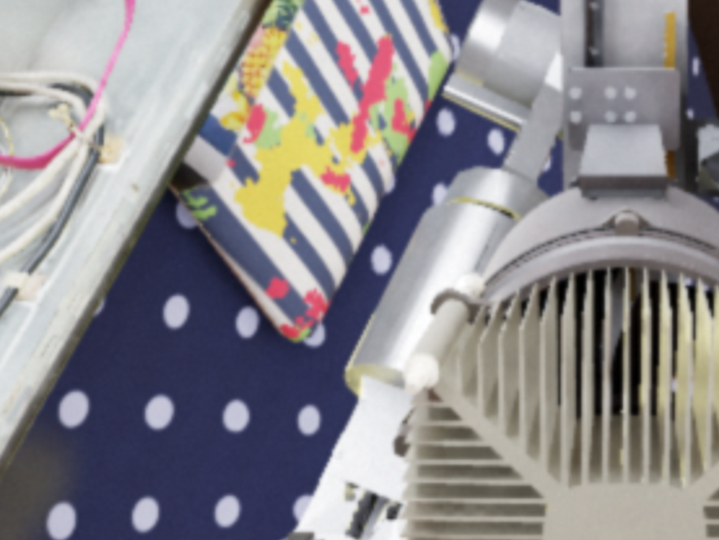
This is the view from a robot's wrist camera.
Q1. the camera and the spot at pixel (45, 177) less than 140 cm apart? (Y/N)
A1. Y.

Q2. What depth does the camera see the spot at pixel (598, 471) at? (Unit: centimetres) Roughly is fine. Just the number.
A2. 20

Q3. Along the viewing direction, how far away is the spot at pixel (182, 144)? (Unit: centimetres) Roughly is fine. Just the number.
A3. 61

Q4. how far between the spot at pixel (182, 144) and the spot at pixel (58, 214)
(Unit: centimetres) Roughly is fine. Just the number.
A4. 7

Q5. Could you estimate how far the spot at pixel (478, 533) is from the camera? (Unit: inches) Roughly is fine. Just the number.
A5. 8

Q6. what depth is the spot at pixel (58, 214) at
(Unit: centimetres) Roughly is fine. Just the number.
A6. 62

